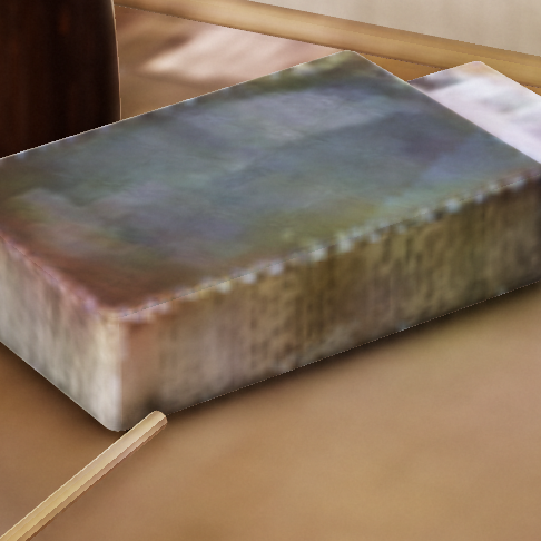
What's the depth to pixel <414, 174>? Use inches. Reply in plain English.
=> From where the picture was taken, pixel <414, 174> is about 36.9 inches away.
Which one's further back, pixel <7, 277> or pixel <340, 23>? Reply in plain English.
=> Seen from the camera, of pixel <7, 277> and pixel <340, 23> the further one is pixel <340, 23>.
How far from pixel <414, 174> is pixel <340, 23>? Use inches. Reply in plain English.
=> Between pixel <340, 23> and pixel <414, 174>, the distance is 6.5 inches.
